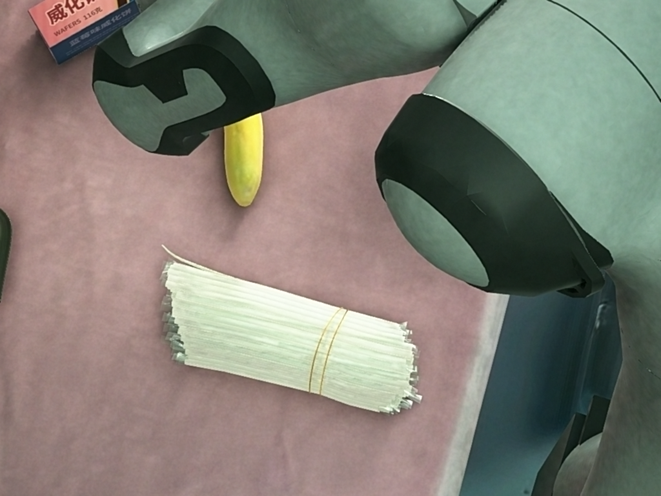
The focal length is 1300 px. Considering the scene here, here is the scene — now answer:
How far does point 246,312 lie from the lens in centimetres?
118.2

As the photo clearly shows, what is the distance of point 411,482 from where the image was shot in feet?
3.848

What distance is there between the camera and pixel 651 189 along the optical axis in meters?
0.576

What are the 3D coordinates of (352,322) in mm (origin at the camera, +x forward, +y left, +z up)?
(1181, -20, -68)

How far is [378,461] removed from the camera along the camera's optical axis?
1.183 metres

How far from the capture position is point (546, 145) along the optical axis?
1.800 ft

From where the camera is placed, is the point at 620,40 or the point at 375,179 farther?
the point at 375,179

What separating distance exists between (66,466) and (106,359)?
0.106 metres

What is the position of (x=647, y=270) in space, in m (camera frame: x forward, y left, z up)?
(0.592, -0.144, -0.010)

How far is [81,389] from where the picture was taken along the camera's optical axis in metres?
1.220

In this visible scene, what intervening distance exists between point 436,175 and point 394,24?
0.095 meters

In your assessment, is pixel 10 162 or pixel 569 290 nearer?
pixel 569 290

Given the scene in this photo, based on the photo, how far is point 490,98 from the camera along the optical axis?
55.5 cm

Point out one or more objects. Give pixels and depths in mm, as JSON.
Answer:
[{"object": "yellow banana", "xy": [237, 137], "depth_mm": 1257}]

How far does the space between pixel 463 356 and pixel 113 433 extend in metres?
0.332

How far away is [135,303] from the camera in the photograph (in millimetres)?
1245
